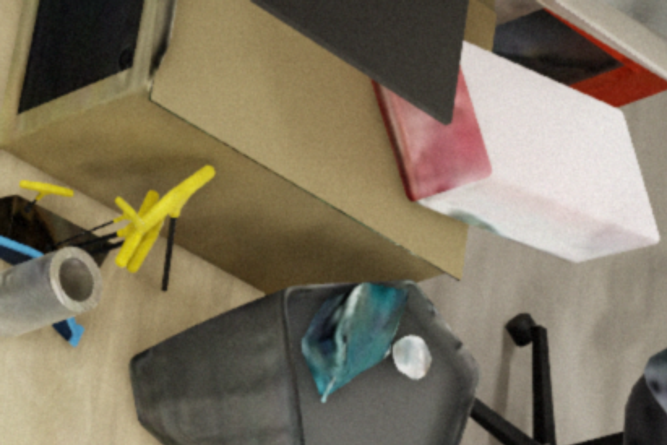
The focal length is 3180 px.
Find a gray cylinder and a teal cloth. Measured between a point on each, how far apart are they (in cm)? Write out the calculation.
Gray cylinder: at (23, 285), depth ≈ 433.7 cm
Teal cloth: at (349, 351), depth ≈ 444.7 cm
Gap in the image plane ≈ 44.8 cm
Depth gap = 444.7 − 433.7 = 11.0 cm
Straight-line distance = √(gap in the image plane² + depth gap²) = √(44.8² + 11.0²) = 46.1 cm
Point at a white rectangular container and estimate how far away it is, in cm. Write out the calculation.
Position in the image: (576, 181)
Opposite edges: (376, 96), (650, 206)
Size in the image = √((650 − 376)² + (206 − 96)²) = 295 px
True size ≈ 44.7 cm
Depth = focal length × true size / size in the image = 3180 × 44.7 / 295 = 481.9 cm
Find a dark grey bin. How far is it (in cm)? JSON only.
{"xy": [391, 408], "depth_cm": 458.0}
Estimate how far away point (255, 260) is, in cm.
472.0
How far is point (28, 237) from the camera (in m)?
4.442
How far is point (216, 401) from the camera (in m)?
4.476
